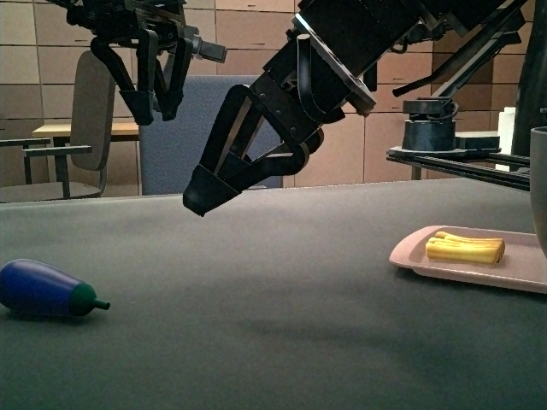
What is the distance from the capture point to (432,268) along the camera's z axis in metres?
0.417

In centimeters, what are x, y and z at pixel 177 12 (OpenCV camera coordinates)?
(-9.8, -19.6, 56.7)

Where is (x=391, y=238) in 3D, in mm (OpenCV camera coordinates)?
(116, 33, 550)

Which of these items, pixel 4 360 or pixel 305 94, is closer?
pixel 305 94

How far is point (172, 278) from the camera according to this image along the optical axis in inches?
17.11

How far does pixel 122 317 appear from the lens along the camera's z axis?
36.0 centimetres

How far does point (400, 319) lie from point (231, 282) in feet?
0.443

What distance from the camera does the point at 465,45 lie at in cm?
28.9

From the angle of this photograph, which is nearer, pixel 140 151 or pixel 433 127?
pixel 433 127

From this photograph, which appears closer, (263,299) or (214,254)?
(263,299)

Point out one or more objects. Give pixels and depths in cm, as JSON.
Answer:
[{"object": "eggplant", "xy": [45, 293], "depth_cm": 34.6}, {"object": "yellow fries", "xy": [486, 251], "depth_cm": 45.0}]

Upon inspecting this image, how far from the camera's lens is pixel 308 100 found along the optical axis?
239 millimetres

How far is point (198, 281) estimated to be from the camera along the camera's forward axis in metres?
0.428

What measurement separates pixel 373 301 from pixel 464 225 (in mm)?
260

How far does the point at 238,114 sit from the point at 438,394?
0.551 ft

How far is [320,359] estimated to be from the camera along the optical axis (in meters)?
0.301

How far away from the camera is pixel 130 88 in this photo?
0.485 metres

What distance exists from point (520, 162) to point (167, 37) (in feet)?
2.588
